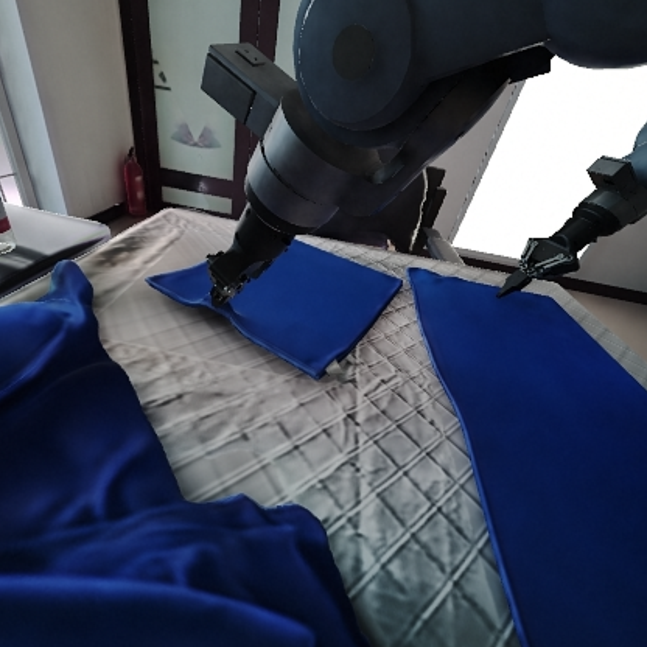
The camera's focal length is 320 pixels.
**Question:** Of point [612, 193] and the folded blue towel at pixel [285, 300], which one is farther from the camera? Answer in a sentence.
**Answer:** Looking at the folded blue towel at pixel [285, 300] and point [612, 193], the one further back is point [612, 193].

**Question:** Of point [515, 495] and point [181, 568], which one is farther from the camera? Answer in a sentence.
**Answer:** Looking at point [181, 568] and point [515, 495], the one further back is point [515, 495].

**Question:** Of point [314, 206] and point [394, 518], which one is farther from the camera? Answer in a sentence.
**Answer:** Looking at point [394, 518] and point [314, 206], the one further back is point [394, 518].

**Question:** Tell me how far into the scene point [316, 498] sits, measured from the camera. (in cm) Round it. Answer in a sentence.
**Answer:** In camera coordinates, point [316, 498] has a depth of 28cm.

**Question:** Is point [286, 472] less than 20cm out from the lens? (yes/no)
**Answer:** no

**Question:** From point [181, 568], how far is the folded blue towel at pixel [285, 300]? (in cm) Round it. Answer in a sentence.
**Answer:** distance from point [181, 568] to the folded blue towel at pixel [285, 300] is roughly 34cm

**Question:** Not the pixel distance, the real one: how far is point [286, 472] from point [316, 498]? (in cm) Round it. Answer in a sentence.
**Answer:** A straight line from point [286, 472] to point [316, 498] would be 3cm long.

